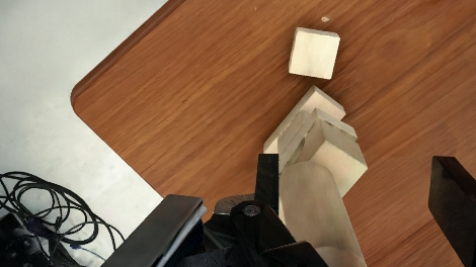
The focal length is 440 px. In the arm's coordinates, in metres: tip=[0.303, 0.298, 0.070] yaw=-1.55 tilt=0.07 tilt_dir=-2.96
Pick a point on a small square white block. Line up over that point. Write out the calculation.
Small square white block: pixel (305, 53)
Where the gripper would land: (316, 67)
Offset right in the picture ~ -0.008 m
Offset up in the picture ~ 0.009 m
Picture right, in the arm's axes = (cos(yaw), sin(yaw)) = (cos(-1.55), sin(-1.55)) = (0.021, -1.000)
Picture up, in the arm's axes = (-sin(yaw), cos(yaw)) = (1.000, 0.021)
Move = offset right * picture right + offset up * picture up = -0.008 * (0.021, -1.000) + 0.009 * (1.000, 0.021) = (0.009, 0.008) m
Target = tip + move = (0.303, 0.298) + (0.009, 0.008) = (0.312, 0.306) m
Distance to move = sqrt(0.009**2 + 0.008**2) = 0.012 m
Already lined up (within 0.02 m)? 0.012 < 0.02, so yes
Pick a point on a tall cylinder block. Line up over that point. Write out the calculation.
Tall cylinder block: pixel (331, 227)
Where the gripper would land: (316, 67)
Offset right in the picture ~ -0.003 m
Offset up in the picture ~ -0.038 m
Picture right, in the arm's axes = (cos(yaw), sin(yaw)) = (cos(-1.55), sin(-1.55)) = (0.021, -1.000)
Picture up, in the arm's axes = (-sin(yaw), cos(yaw)) = (1.000, 0.021)
Move = offset right * picture right + offset up * picture up = -0.003 * (0.021, -1.000) + (-0.038) * (1.000, 0.021) = (-0.038, 0.002) m
Target = tip + move = (0.303, 0.298) + (-0.038, 0.002) = (0.265, 0.300) m
Distance to move = sqrt((-0.038)**2 + 0.002**2) = 0.038 m
Already lined up (within 0.02 m)? 0.038 >= 0.02, so no
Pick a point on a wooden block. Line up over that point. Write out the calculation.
Wooden block: pixel (323, 140)
Where the gripper would land: (316, 67)
Offset right in the picture ~ -0.002 m
Offset up in the picture ~ -0.020 m
Picture right, in the arm's axes = (cos(yaw), sin(yaw)) = (cos(-1.55), sin(-1.55)) = (0.021, -1.000)
Picture up, in the arm's axes = (-sin(yaw), cos(yaw)) = (1.000, 0.021)
Move = offset right * picture right + offset up * picture up = -0.002 * (0.021, -1.000) + (-0.020) * (1.000, 0.021) = (-0.020, 0.002) m
Target = tip + move = (0.303, 0.298) + (-0.020, 0.002) = (0.283, 0.300) m
Distance to move = sqrt((-0.020)**2 + 0.002**2) = 0.02010 m
Already lined up (within 0.02 m)? 0.02010 >= 0.02, so no
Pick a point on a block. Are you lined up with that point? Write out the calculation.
Block: pixel (300, 122)
Where the gripper would land: (316, 67)
Offset right in the picture ~ -0.011 m
Offset up in the picture ~ -0.034 m
Picture right, in the arm's axes = (cos(yaw), sin(yaw)) = (cos(-1.55), sin(-1.55)) = (0.021, -1.000)
Picture up, in the arm's axes = (-sin(yaw), cos(yaw)) = (1.000, 0.021)
Move = offset right * picture right + offset up * picture up = -0.011 * (0.021, -1.000) + (-0.034) * (1.000, 0.021) = (-0.034, 0.010) m
Target = tip + move = (0.303, 0.298) + (-0.034, 0.010) = (0.269, 0.308) m
Distance to move = sqrt((-0.034)**2 + 0.010**2) = 0.035 m
Lined up (within 0.02 m)? 0.035 >= 0.02, so no
